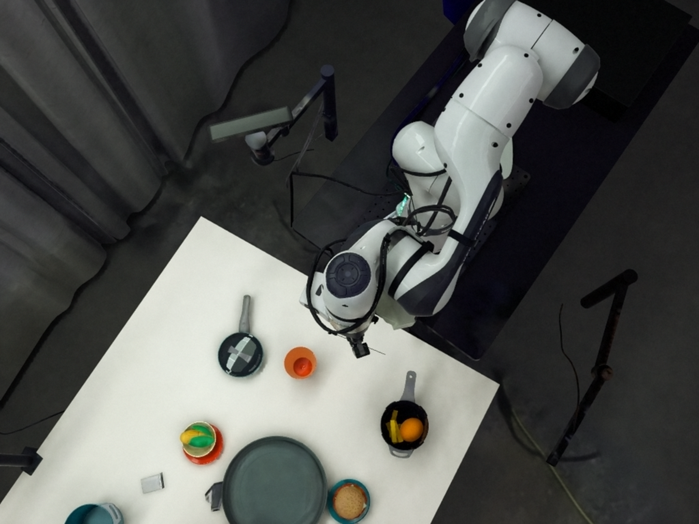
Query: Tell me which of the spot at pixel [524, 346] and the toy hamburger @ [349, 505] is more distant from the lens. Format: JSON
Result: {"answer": "spot at pixel [524, 346]"}
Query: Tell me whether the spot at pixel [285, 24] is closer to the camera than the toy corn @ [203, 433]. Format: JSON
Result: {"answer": false}
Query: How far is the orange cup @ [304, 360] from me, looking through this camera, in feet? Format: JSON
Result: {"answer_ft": 5}
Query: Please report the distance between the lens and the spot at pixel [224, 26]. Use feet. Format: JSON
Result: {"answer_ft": 8}
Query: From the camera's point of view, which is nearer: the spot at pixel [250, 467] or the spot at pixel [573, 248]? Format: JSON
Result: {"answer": "spot at pixel [250, 467]"}
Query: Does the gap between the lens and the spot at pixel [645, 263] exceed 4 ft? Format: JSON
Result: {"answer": true}
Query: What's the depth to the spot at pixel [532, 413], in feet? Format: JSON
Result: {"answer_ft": 7}
